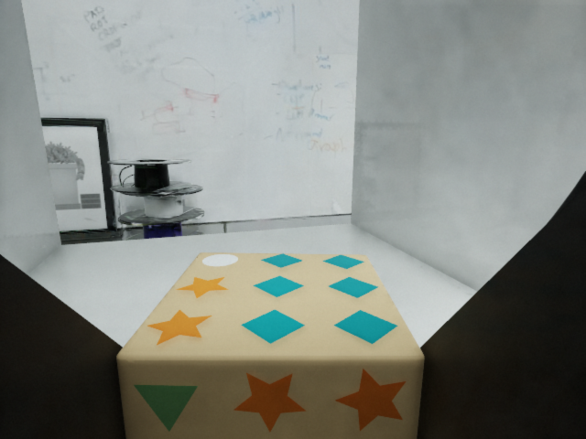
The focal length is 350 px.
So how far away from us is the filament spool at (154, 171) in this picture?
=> 87.0 centimeters
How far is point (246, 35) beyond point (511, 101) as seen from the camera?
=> 86.8 centimeters
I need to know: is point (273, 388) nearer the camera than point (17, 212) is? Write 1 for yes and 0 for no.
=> 1
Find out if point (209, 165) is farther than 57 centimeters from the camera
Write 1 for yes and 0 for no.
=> 1
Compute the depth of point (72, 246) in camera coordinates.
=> 31.5 centimeters
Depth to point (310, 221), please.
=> 125.5 centimeters
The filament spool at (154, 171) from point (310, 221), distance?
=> 57.4 centimeters
